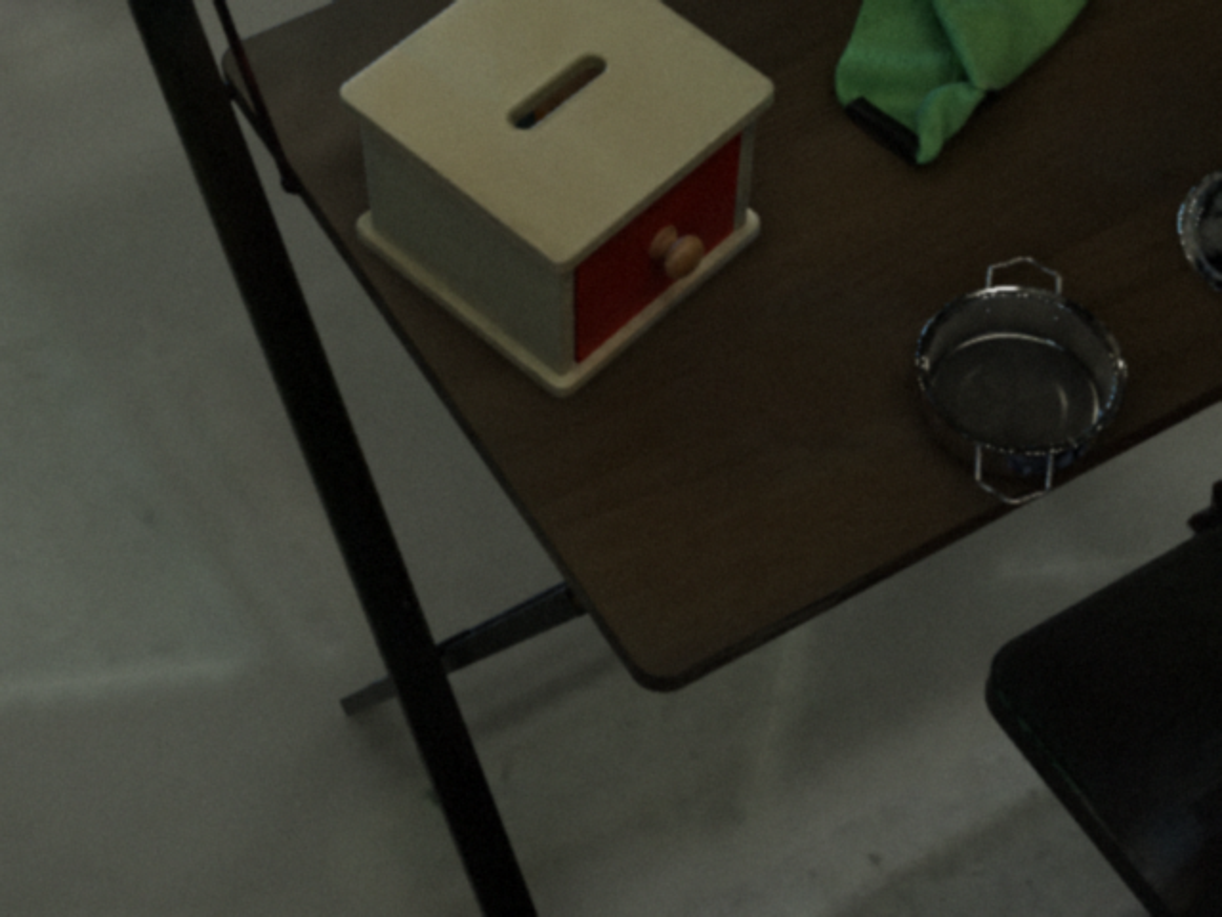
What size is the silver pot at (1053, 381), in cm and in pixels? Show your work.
Real size: about 9.8 cm
Opposite edges: (949, 302), (1084, 452)
Apparent size = sqrt((1084 - 949)^2 + (452 - 302)^2) = 202 px
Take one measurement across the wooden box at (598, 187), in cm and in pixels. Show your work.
Real size: about 19.1 cm
Opposite edges: (409, 36), (710, 276)
Apparent size = sqrt((710 - 409)^2 + (276 - 36)^2) = 385 px
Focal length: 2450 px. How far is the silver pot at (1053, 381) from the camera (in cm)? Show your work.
Distance from the camera = focal length * real size / apparent size = 2450 * 9.8 / 202 = 118.9 cm
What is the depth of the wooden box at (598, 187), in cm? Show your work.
Distance from the camera = focal length * real size / apparent size = 2450 * 19.1 / 385 = 121.5 cm
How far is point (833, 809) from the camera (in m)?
1.836
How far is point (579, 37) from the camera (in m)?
1.168
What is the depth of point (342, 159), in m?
1.270
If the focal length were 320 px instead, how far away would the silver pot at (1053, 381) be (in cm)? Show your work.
Distance from the camera = focal length * real size / apparent size = 320 * 9.8 / 202 = 15.5 cm
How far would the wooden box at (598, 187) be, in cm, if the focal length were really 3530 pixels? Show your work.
Distance from the camera = focal length * real size / apparent size = 3530 * 19.1 / 385 = 175.1 cm
